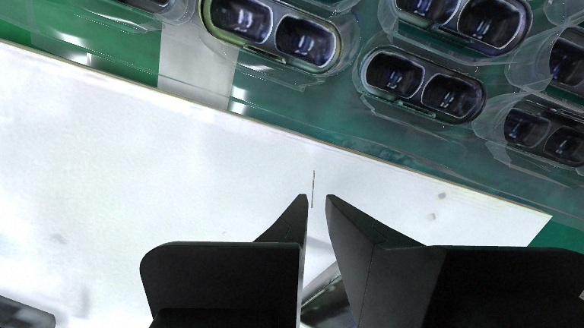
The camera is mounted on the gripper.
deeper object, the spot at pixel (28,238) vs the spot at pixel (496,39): the spot at pixel (28,238)
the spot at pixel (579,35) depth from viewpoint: 8.9 cm
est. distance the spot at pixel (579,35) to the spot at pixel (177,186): 21.6 cm
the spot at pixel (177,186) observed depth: 12.1 cm
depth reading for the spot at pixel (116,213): 12.7 cm
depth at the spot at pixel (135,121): 10.8 cm
